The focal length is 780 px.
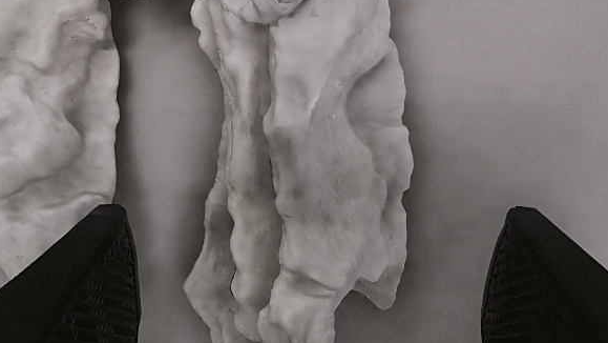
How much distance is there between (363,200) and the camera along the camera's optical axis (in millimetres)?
133

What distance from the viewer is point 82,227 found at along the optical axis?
4.23 inches

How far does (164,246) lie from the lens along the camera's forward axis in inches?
6.26

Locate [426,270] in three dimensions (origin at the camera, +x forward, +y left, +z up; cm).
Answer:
(16.1, -2.5, -2.1)

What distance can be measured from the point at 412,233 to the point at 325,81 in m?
0.055

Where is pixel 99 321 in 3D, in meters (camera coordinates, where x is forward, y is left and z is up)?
(0.102, 0.027, -0.020)

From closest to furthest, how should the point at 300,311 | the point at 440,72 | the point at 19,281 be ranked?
the point at 19,281 → the point at 300,311 → the point at 440,72

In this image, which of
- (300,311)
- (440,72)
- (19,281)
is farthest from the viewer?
(440,72)

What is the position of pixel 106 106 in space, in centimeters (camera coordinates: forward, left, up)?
(14.3, 3.6, 1.2)

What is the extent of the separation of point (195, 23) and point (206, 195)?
4.0cm

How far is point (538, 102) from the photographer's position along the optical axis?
0.490 feet

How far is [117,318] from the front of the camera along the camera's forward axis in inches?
4.34

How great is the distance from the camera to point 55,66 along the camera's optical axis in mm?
131

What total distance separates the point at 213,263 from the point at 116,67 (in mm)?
42

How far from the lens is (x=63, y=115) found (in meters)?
0.134

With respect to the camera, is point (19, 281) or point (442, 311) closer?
point (19, 281)

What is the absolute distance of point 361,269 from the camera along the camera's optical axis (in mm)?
132

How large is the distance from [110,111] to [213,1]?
3.3cm

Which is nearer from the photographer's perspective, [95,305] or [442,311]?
[95,305]

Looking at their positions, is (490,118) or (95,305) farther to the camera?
(490,118)

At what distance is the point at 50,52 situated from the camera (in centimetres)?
13.0

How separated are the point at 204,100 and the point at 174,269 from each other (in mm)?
36

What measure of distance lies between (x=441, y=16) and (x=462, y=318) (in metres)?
0.063
